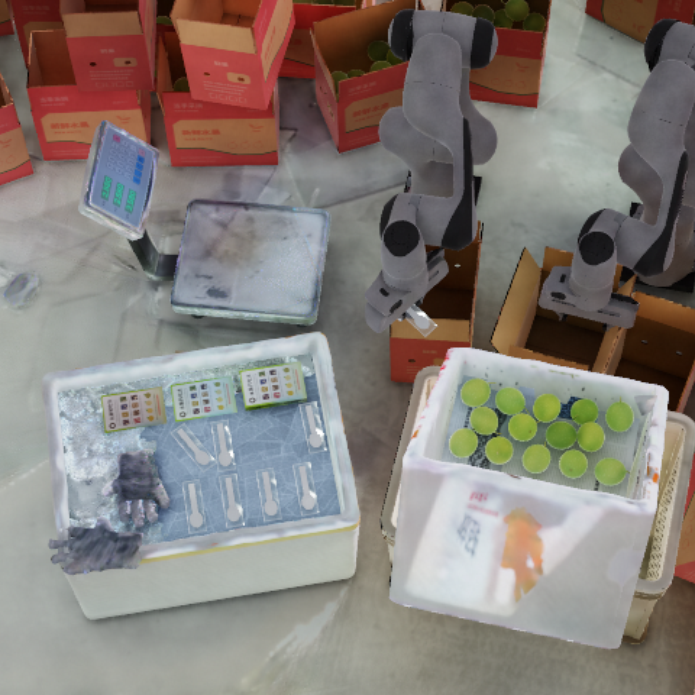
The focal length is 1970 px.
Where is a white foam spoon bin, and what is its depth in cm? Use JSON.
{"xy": [191, 575], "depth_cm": 396.3}
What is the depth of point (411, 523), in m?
3.46
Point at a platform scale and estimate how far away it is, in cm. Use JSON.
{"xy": [228, 255], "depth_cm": 442.6}
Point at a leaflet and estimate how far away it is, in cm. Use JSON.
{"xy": [131, 411], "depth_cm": 403.3}
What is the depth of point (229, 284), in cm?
438.6
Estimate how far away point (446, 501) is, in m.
3.43
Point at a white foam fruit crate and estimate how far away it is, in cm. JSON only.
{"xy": [448, 566], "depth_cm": 347.5}
